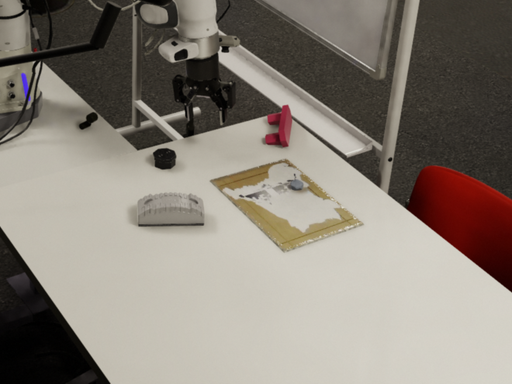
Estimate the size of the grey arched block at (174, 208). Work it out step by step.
Real span ≈ 13.8 cm
Edges: (137, 209), (203, 208)
Apparent span = √((203 − 137)² + (209 − 208)²) = 66 px
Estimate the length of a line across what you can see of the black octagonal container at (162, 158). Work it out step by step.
Real span ≈ 5.1 cm
Edges: (153, 158), (175, 158)
Apparent span = 175 − 153 = 22 px
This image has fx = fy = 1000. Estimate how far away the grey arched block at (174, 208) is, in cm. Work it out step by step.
Depth = focal length × real span ÷ apparent span = 1000 × 13.8 ÷ 66 = 209.1 cm
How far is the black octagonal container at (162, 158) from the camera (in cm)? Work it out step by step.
Depth = focal length × real span ÷ apparent span = 1000 × 5.1 ÷ 22 = 231.8 cm
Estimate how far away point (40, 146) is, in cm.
231.2
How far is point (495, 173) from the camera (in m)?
3.78
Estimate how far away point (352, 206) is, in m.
2.20
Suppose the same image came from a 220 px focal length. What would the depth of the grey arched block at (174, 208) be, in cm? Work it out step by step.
Depth = focal length × real span ÷ apparent span = 220 × 13.8 ÷ 66 = 46.0 cm
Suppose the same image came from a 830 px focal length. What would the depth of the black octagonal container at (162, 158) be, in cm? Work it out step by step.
Depth = focal length × real span ÷ apparent span = 830 × 5.1 ÷ 22 = 192.4 cm
